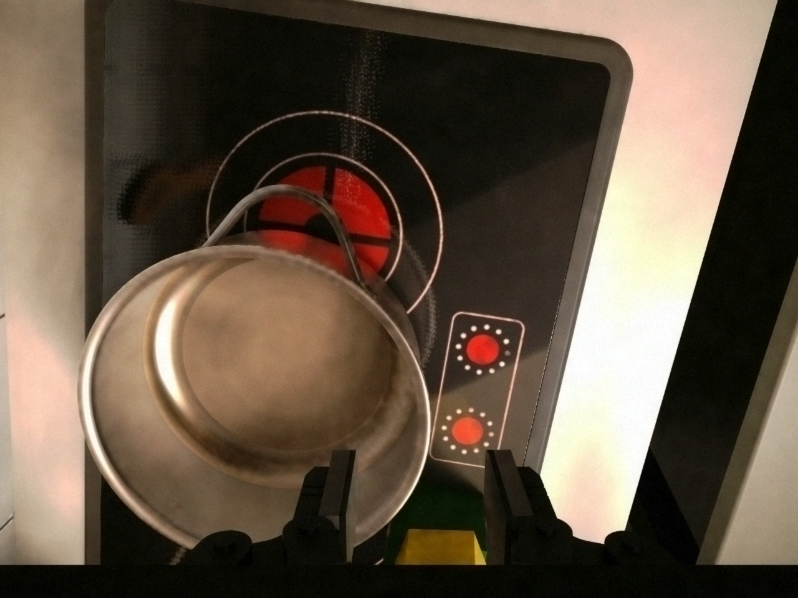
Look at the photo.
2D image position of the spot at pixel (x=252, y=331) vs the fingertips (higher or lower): Higher
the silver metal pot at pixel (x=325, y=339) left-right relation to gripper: Left
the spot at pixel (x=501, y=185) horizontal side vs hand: Right
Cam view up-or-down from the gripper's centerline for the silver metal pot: Up
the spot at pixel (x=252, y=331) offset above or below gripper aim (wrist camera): 0.016 meters up
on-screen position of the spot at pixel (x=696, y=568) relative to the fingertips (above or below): Below
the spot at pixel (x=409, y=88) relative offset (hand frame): 0.003 meters to the left, then 0.110 meters up, then 0.085 meters forward
